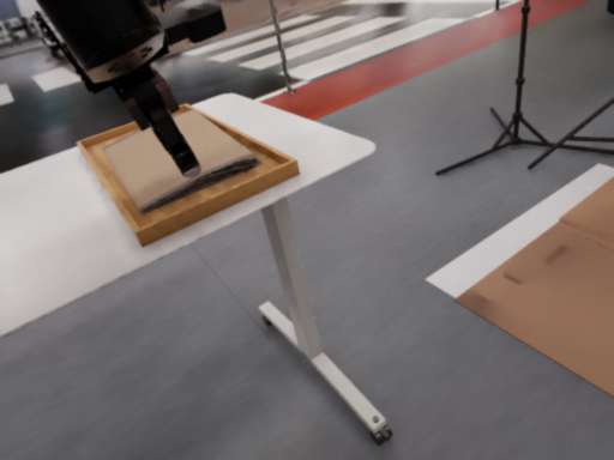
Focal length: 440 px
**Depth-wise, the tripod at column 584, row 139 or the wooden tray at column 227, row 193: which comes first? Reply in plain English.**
The closer one is the wooden tray.

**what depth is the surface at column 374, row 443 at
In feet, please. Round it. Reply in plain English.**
Roughly 4 feet from the viewpoint.

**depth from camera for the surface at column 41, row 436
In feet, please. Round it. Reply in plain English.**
About 4 feet from the camera.

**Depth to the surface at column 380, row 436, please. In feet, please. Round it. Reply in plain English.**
4 feet from the camera.

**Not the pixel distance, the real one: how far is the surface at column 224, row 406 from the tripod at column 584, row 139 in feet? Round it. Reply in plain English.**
The distance is about 6 feet.

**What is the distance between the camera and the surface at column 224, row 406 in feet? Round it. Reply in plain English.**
Maybe 4 feet.

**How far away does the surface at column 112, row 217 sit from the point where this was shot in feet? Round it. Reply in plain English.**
Maybe 2 feet.

